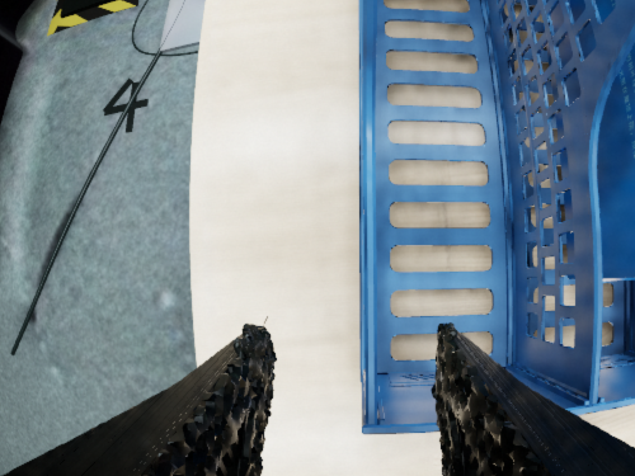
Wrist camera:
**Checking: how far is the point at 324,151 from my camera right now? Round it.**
0.23 meters or so.

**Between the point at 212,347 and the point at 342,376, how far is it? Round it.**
Looks like 0.08 meters.

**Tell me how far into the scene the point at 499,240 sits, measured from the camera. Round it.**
About 0.21 meters from the camera.

